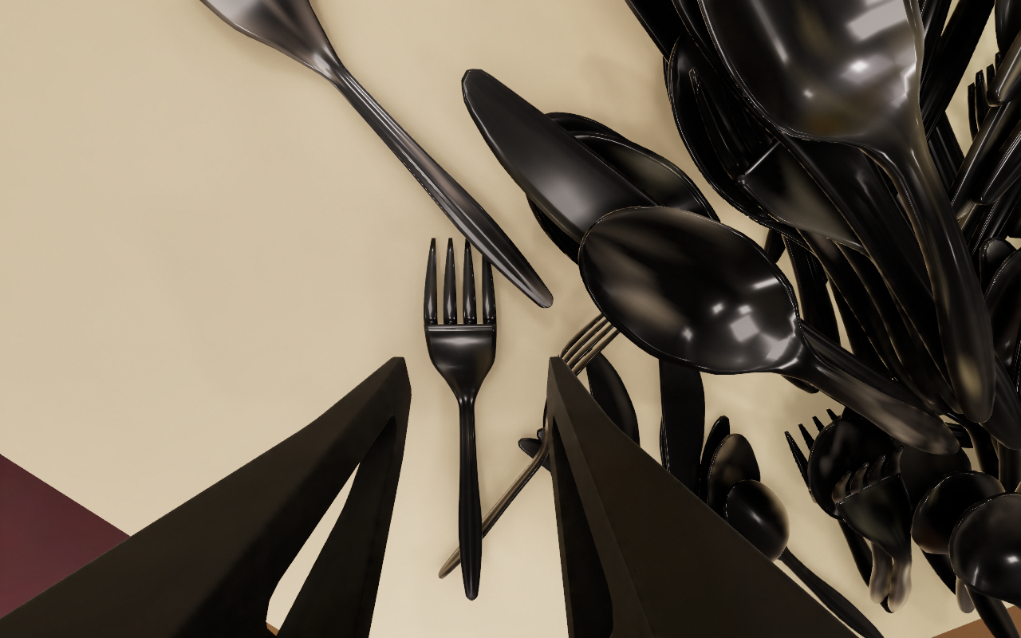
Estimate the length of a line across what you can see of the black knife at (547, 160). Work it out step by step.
Physical size ~ 1.3 cm
Endpoints: (524, 192), (569, 133)
Size in pixels = sqrt((569 - 524)**2 + (192 - 133)**2) = 74 px
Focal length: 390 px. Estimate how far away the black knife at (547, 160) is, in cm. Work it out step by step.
Distance from the camera = focal length * physical size / size in pixels = 390 * 1.3 / 74 = 6.9 cm
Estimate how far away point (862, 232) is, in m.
0.085
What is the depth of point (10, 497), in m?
0.399
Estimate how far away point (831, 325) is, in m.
0.132
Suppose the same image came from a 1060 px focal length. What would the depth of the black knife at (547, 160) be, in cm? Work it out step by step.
Distance from the camera = focal length * physical size / size in pixels = 1060 * 1.3 / 74 = 18.6 cm
